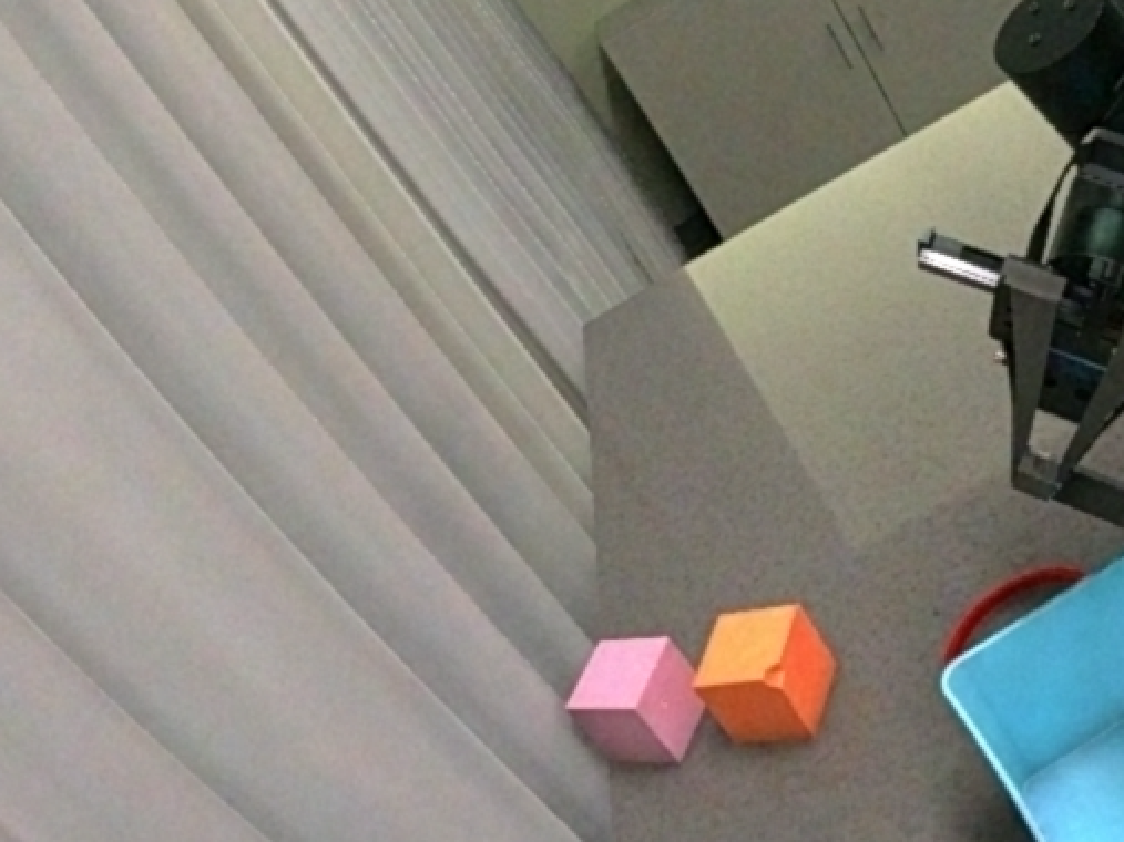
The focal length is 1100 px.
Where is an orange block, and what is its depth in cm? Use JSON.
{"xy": [779, 672], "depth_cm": 63.7}
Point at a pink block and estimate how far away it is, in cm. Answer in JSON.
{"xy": [635, 716], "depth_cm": 68.3}
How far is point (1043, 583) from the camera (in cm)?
62.1
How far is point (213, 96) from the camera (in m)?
0.729
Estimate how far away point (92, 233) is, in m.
0.521
